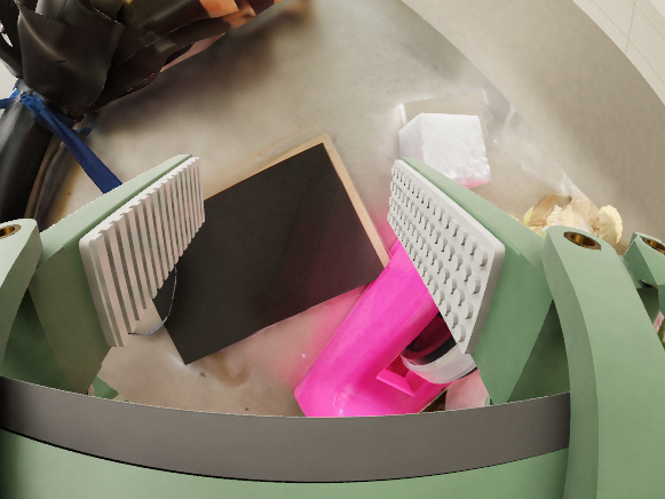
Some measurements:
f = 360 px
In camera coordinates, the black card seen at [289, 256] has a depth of 10.7 inches.
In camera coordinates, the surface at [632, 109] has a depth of 12.0 inches.
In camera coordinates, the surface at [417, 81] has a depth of 11.0 inches.
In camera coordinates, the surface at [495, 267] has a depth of 2.1 inches.
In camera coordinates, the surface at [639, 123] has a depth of 12.0 inches.
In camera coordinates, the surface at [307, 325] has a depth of 10.9 inches.
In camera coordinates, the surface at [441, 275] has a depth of 2.9 inches.
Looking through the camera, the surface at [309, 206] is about 10.7 inches away.
